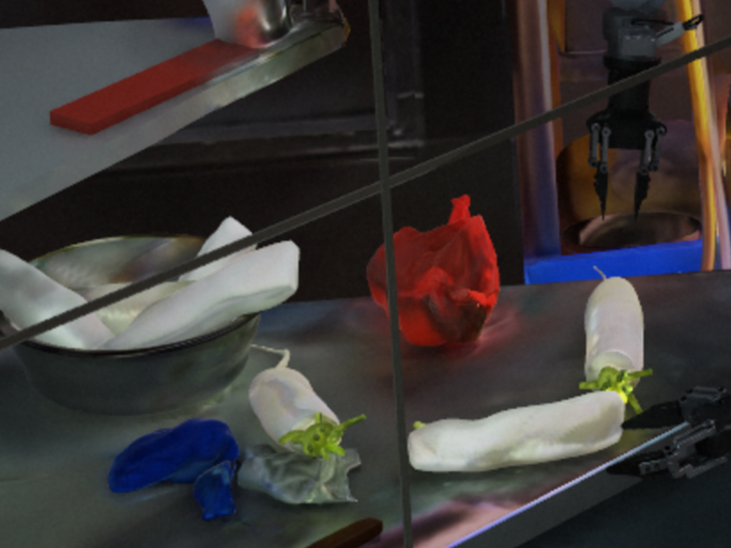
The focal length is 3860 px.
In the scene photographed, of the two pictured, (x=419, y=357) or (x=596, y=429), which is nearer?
(x=596, y=429)

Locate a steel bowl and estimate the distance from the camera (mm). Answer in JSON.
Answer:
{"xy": [158, 375], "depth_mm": 4176}

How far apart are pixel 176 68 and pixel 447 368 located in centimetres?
47.0

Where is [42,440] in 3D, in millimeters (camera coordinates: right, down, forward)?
(-352, 181, 4209)

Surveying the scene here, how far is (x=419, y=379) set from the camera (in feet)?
14.07

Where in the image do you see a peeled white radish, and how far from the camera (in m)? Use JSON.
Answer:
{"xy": [592, 432], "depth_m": 4.067}

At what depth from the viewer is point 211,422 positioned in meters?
4.12

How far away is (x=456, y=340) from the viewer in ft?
14.24

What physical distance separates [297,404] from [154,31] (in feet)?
1.64

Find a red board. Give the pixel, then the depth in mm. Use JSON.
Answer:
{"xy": [213, 63], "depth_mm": 4154}

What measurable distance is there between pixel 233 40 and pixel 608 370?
543 millimetres

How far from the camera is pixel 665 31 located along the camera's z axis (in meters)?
4.46

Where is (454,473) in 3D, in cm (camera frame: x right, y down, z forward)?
(9.4, 21.1, 407.6)

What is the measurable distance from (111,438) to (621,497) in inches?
21.92

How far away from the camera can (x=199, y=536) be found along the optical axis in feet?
13.07

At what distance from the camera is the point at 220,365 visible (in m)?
4.22

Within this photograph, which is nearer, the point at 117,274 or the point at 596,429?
the point at 596,429

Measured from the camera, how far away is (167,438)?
413.3 centimetres

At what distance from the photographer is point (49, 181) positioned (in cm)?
393.9

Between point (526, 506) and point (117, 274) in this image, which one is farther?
point (117, 274)
